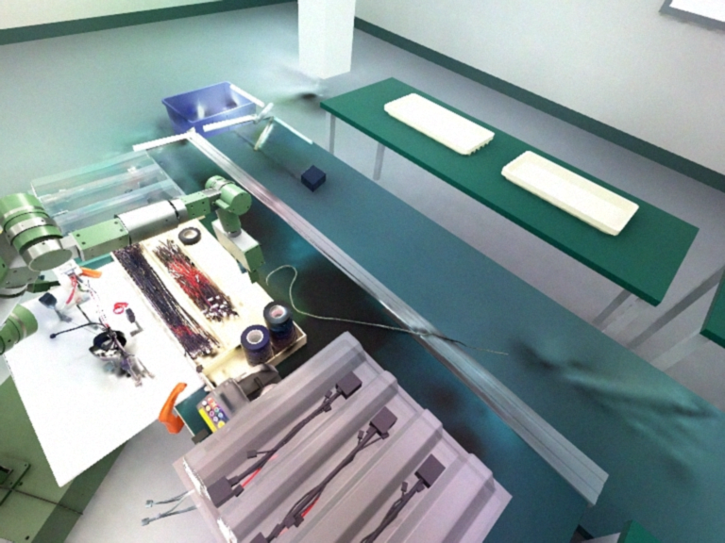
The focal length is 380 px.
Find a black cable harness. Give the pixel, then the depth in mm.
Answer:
(380,422), 829 mm

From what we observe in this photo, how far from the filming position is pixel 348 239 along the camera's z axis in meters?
1.780

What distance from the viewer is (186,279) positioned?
1.290 meters

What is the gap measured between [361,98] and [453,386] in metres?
1.882

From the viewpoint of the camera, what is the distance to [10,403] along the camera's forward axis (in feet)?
4.964

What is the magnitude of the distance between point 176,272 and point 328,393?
29.14 inches

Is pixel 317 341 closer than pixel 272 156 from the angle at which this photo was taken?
Yes

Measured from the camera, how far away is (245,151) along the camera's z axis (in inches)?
85.27

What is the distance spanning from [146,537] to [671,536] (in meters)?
1.791

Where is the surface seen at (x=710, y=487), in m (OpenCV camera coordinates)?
(1.104, 0.688, 1.211)

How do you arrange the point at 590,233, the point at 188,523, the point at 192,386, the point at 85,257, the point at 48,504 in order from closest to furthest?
the point at 85,257
the point at 192,386
the point at 48,504
the point at 188,523
the point at 590,233

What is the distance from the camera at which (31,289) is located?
1663 mm

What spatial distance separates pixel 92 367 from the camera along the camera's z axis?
1.069 meters

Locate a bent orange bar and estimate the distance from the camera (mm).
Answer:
[168,417], 990 mm

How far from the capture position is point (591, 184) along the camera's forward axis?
190.4 cm

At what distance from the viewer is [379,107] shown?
7.549 feet

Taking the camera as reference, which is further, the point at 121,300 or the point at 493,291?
the point at 493,291

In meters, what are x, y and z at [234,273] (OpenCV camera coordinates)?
(-0.451, 0.008, 1.344)

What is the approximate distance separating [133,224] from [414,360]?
856mm
